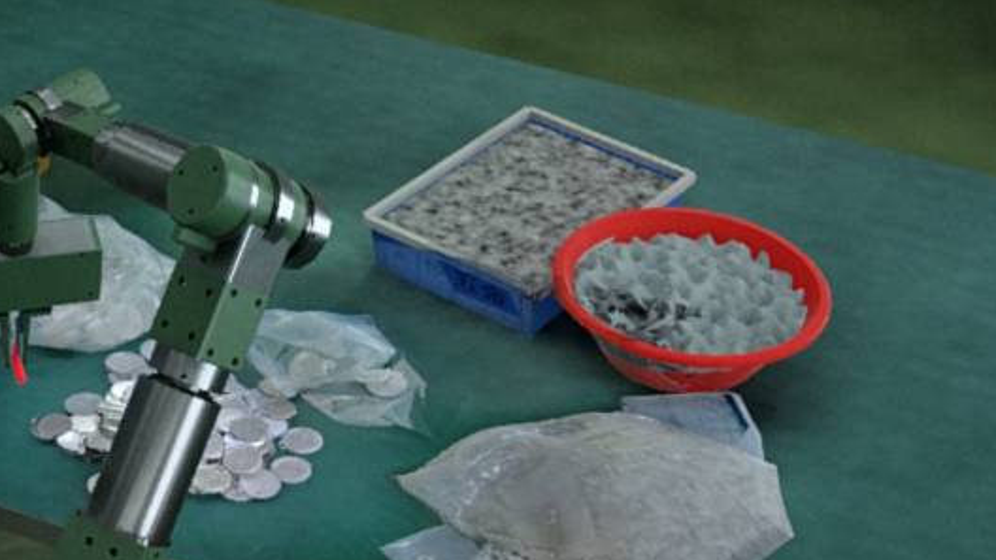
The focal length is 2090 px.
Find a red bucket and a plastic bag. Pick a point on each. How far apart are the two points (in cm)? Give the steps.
Red bucket: pixel (695, 229), depth ≈ 233.6 cm
Plastic bag: pixel (512, 483), depth ≈ 202.2 cm
Difference in the image plane ≈ 36.4 cm
Depth difference = 233.6 - 202.2 = 31.4 cm
Distance = √(difference in the image plane² + depth difference²) = √(36.4² + 31.4²) = 48.1 cm
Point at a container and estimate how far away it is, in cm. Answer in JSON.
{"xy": [483, 200], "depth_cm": 238.1}
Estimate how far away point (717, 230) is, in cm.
233.1
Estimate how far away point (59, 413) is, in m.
2.12
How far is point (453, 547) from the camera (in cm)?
199.5
